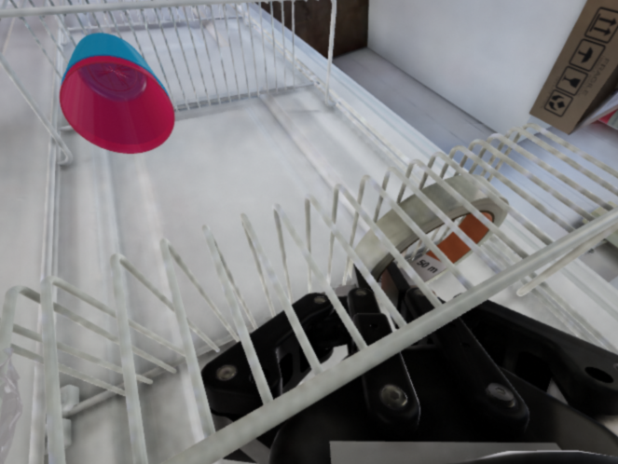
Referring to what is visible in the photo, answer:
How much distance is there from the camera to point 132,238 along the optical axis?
0.252 meters

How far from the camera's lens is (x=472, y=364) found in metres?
0.073

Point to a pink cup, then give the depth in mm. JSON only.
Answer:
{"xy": [114, 98], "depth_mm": 306}

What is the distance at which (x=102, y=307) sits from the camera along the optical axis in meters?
0.103

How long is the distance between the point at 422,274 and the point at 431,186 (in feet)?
0.295

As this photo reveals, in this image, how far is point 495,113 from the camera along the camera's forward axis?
2.662 feet

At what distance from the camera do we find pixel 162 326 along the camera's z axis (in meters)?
0.203

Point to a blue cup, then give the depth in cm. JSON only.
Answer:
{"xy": [103, 44], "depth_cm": 24.7}

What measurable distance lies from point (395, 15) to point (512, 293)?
3.791 feet

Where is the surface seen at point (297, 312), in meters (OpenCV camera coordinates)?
(-0.004, 0.031, 0.108)

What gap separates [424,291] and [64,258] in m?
0.265

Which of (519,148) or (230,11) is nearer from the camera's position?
(519,148)

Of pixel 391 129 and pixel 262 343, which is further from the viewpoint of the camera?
pixel 391 129

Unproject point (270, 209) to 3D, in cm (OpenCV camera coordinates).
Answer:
(-3.5, -2.1, 26.9)

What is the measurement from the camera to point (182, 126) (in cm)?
35.4

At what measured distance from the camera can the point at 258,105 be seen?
0.403 meters

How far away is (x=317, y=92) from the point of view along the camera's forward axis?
41.4cm

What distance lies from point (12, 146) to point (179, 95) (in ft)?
0.600

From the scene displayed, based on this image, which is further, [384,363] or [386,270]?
[386,270]
